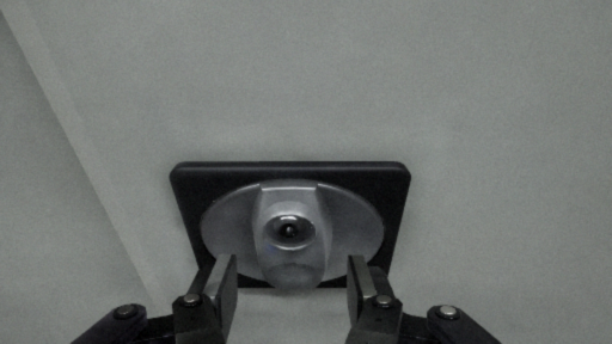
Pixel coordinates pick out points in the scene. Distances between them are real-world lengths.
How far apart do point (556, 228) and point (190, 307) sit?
151 millimetres

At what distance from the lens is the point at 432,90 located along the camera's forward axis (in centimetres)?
15.1

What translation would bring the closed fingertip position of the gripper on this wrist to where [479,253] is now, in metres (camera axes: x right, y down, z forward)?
(0.083, -0.005, 0.021)

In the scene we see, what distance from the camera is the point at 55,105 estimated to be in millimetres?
156

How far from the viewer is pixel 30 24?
0.440ft

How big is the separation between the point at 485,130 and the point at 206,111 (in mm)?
92

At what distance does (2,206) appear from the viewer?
10.03 inches

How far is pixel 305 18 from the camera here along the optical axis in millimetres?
132

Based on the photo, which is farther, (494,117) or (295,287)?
(295,287)

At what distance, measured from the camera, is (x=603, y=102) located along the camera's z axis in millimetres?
154

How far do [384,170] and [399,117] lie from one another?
0.021m

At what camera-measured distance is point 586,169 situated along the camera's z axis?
17.7 cm

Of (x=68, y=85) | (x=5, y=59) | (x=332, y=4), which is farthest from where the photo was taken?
(x=5, y=59)

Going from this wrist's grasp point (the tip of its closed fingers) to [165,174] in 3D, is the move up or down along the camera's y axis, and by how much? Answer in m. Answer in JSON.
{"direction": "up", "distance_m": 0.041}

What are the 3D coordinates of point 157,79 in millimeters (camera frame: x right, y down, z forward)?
(-45, -28, 148)

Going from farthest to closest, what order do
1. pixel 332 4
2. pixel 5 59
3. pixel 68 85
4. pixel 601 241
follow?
pixel 601 241
pixel 5 59
pixel 68 85
pixel 332 4

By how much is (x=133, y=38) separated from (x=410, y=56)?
0.078 metres

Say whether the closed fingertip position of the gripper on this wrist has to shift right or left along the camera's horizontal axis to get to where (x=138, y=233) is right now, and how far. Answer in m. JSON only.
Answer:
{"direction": "left", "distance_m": 0.066}

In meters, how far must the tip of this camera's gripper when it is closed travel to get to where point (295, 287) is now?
0.020

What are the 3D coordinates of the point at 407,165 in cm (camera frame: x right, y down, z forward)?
(3.6, -0.2, 17.7)

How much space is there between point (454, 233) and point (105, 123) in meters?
0.143

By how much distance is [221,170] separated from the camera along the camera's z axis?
172 mm

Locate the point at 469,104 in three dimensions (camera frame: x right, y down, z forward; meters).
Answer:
(0.051, -0.021, 0.155)

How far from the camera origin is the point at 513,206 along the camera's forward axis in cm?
19.4

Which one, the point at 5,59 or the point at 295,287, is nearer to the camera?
the point at 5,59

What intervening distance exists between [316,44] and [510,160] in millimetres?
84

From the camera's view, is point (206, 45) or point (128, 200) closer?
point (206, 45)
